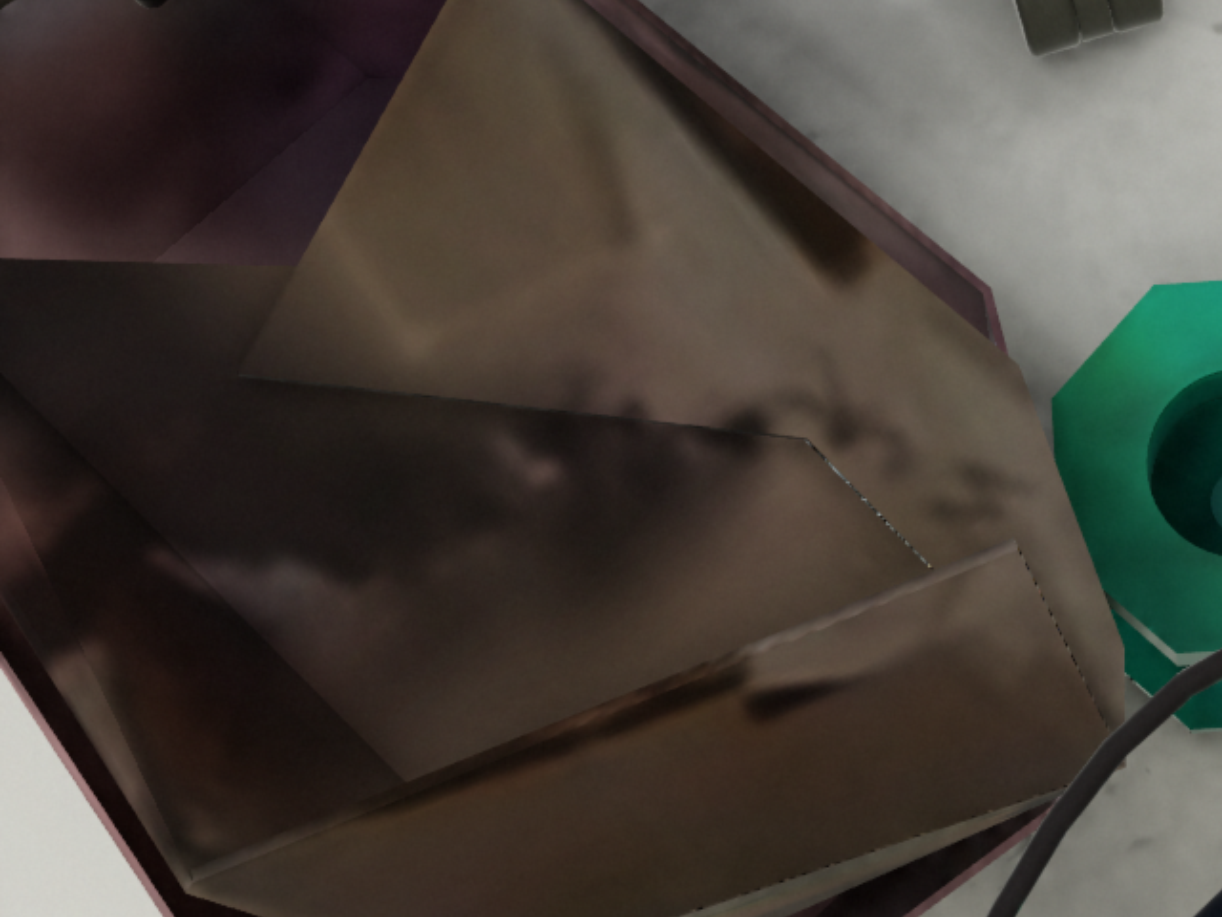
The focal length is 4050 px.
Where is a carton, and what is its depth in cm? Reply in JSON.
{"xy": [562, 749], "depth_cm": 95.2}
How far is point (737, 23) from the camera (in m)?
1.61
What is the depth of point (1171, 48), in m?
1.59
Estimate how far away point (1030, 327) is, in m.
1.58
